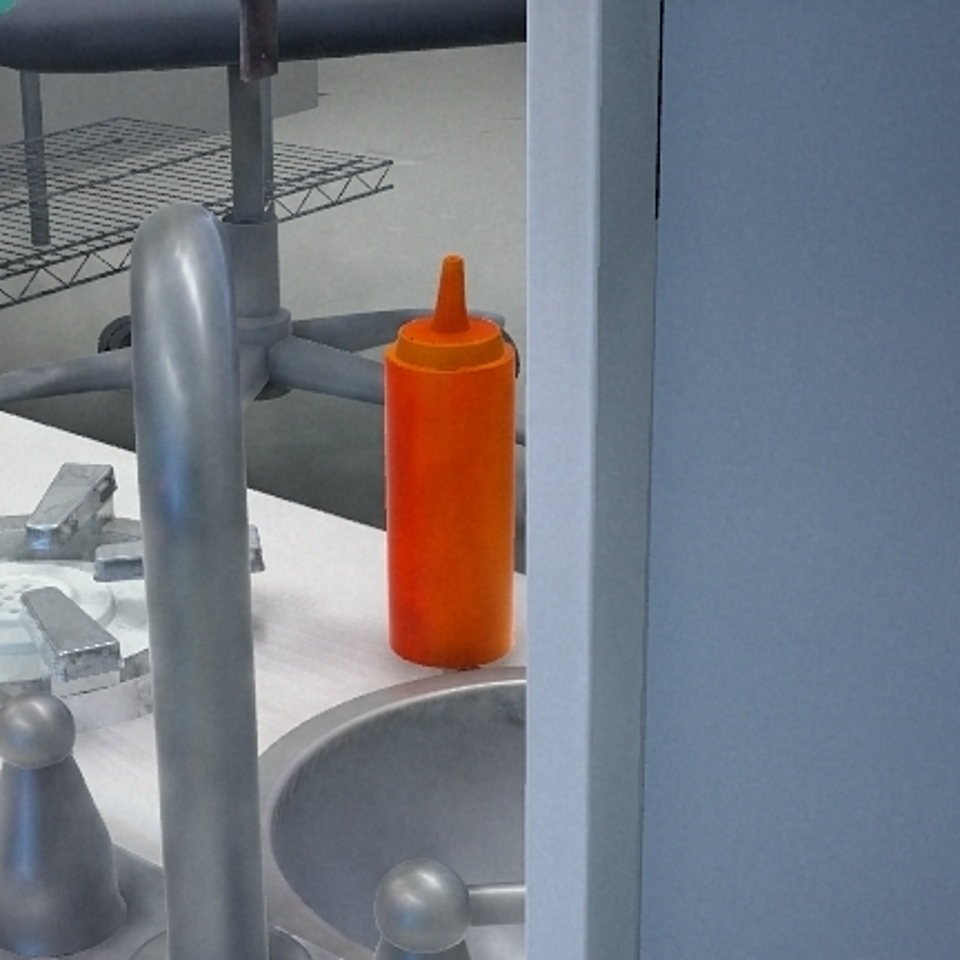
The real-world width of the orange-red squeeze bottle at <454, 523> is close to 1.4 inches.
In the real world, the longest dimension of the orange-red squeeze bottle at <454, 523> is about 3.7 inches.
Comparing the orange-red squeeze bottle at <454, 523> and the faucet handle at <56, 907>, the more distant object is the orange-red squeeze bottle.
